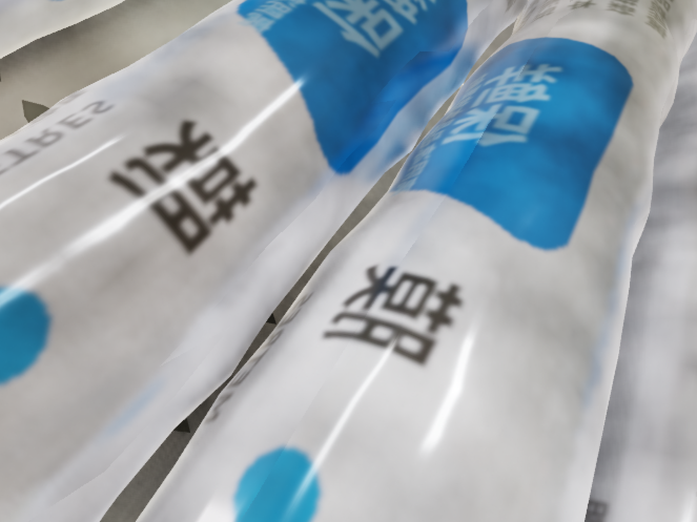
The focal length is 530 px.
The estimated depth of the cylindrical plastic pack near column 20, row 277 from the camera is 45 mm.
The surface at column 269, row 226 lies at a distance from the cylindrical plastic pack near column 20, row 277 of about 29 mm.
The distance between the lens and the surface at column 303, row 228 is 72 mm.
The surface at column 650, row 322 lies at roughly 101 mm from the camera.
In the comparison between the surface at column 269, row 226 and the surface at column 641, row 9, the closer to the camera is the surface at column 269, row 226.
